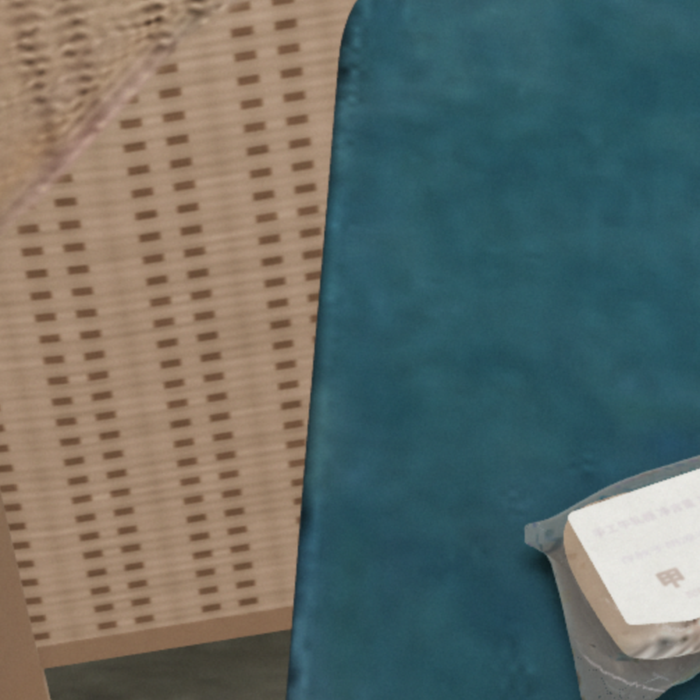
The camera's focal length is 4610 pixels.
How far off is pixel column 458, row 469 from whoever took this picture?
[A] 197 cm [B] 95 cm
-> [A] 197 cm
Order pixel column 555, row 514 and pixel column 260, row 619 by distance to the camera: which is closest?
[A] pixel column 555, row 514 [B] pixel column 260, row 619
-> [A] pixel column 555, row 514
Which is nearer to us in this shot, pixel column 372, row 32 or pixel column 273, row 370?
[A] pixel column 372, row 32 [B] pixel column 273, row 370
-> [A] pixel column 372, row 32
For this image, determine the depth of pixel column 414, row 20.
[A] 438 cm [B] 212 cm
-> [B] 212 cm
